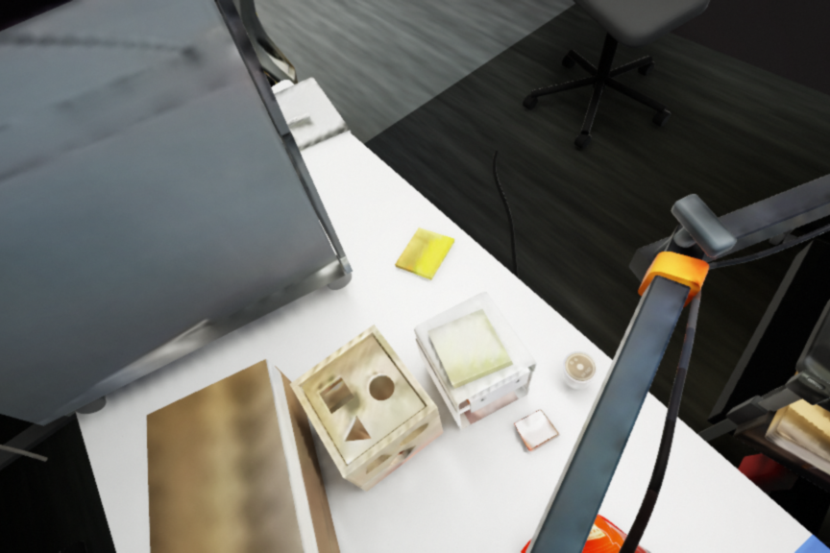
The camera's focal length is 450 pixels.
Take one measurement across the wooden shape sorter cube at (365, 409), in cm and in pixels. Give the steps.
Real size ≈ 19.2 cm
Edge pixels: (326, 357), (405, 462)
Size in pixels = sqrt((405 - 326)^2 + (462 - 357)^2) = 131 px
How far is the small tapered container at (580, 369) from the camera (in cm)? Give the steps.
Real size ≈ 5.6 cm
Edge pixels: (580, 351), (580, 389)
Size in pixels = 389 - 351 = 38 px
Depth = focal length * real size / size in pixels = 450 * 5.6 / 38 = 66.3 cm
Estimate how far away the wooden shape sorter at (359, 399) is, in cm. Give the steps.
Real size ≈ 11.7 cm
Edge pixels: (324, 426), (398, 371)
Size in pixels = sqrt((398 - 324)^2 + (426 - 371)^2) = 92 px
Depth = focal length * real size / size in pixels = 450 * 11.7 / 92 = 57.2 cm
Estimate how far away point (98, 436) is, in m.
0.780
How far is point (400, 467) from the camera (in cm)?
66.0
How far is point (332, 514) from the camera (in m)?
0.646
